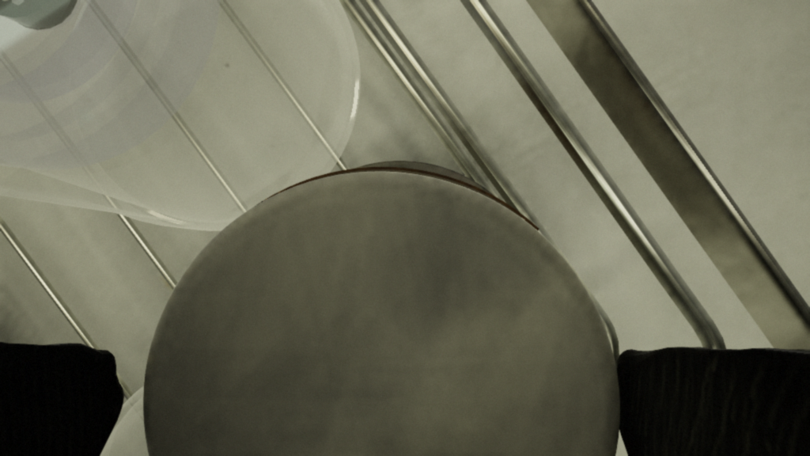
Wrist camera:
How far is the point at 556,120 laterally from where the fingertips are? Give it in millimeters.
33 mm right.
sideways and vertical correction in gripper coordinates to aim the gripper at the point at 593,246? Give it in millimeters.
67 mm right, 39 mm down.
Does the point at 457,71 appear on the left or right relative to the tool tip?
Right.
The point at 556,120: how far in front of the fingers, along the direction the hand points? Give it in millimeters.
Roughly 31 mm.
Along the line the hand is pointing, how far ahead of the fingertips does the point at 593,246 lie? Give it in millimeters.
Roughly 89 mm.
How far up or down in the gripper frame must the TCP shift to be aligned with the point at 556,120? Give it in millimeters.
22 mm up.
